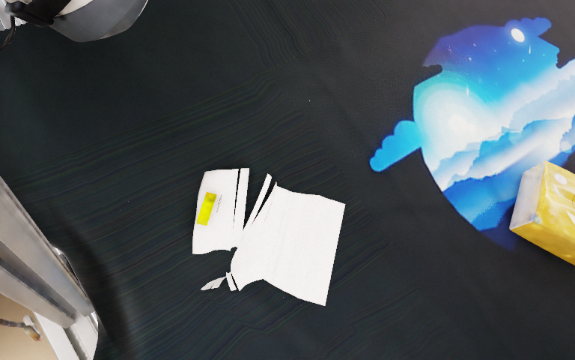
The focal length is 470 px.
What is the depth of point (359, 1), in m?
0.67
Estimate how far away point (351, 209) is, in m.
0.55
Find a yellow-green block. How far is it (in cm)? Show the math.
Pixel: (209, 203)
Edges: (201, 224), (211, 193)
Size in the image = √((211 − 201)² + (224 − 193)²) = 33 px
True size ≈ 3.5 cm
Distance = focal length × true size ÷ size in the image = 470 × 3.5 ÷ 33 = 49.8 cm
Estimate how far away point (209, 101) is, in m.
0.56
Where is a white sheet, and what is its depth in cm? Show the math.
Pixel: (285, 243)
Edges: (194, 225), (337, 243)
Size in the image = √((337 − 194)² + (243 − 225)²) = 144 px
True size ≈ 16.0 cm
Distance = focal length × true size ÷ size in the image = 470 × 16.0 ÷ 144 = 52.2 cm
